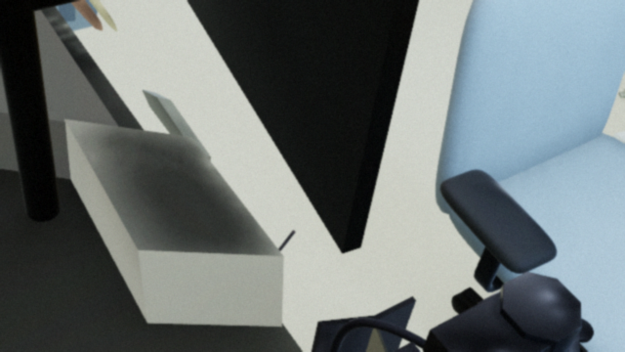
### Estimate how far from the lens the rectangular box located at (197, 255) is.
roughly 0.856 m

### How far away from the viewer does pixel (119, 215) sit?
roughly 0.875 m

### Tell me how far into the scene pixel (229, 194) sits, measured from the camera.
roughly 0.916 m

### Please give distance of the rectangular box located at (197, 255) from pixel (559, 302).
roughly 0.561 m

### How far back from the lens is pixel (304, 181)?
roughly 0.915 m

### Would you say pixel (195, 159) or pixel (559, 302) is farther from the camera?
pixel (559, 302)

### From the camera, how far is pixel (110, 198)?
roughly 0.891 m

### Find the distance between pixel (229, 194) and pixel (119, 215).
roughly 0.121 m

